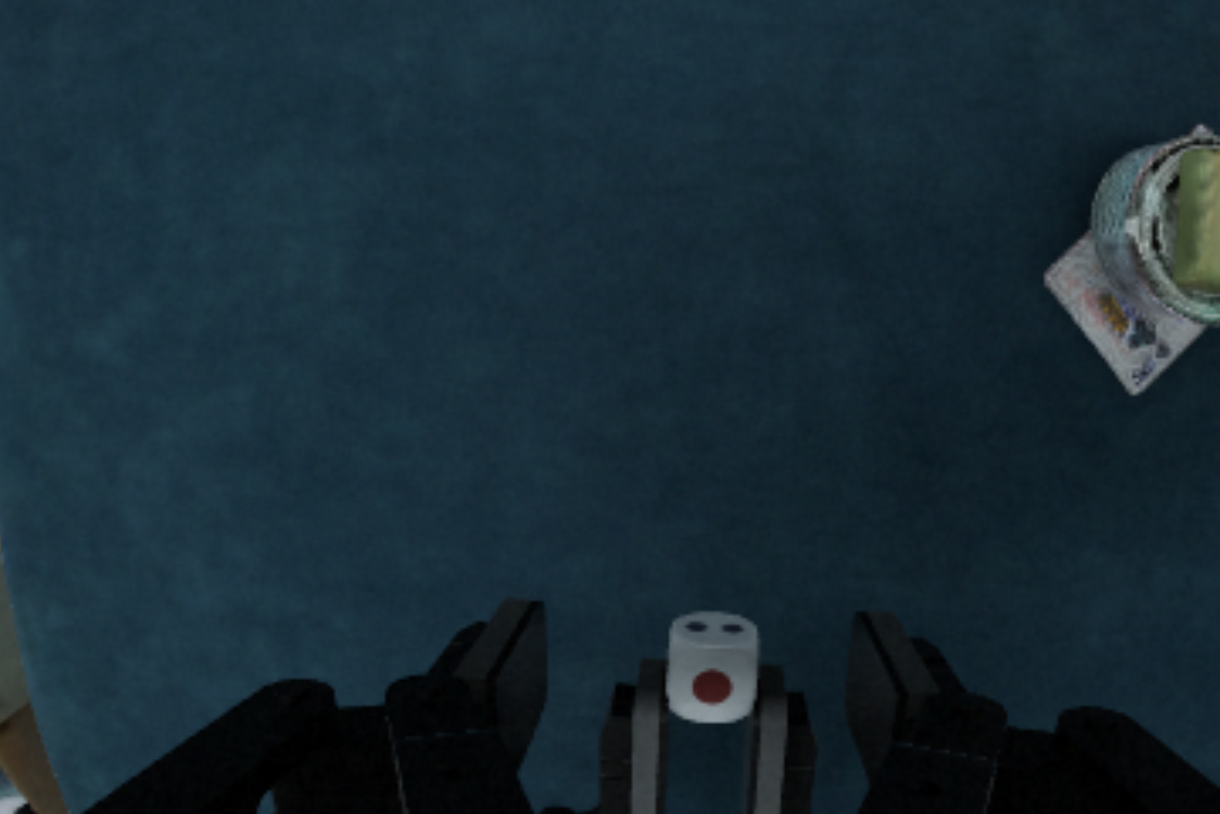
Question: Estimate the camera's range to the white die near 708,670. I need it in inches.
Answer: 6.2in.

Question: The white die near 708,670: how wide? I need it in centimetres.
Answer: 1.7cm.

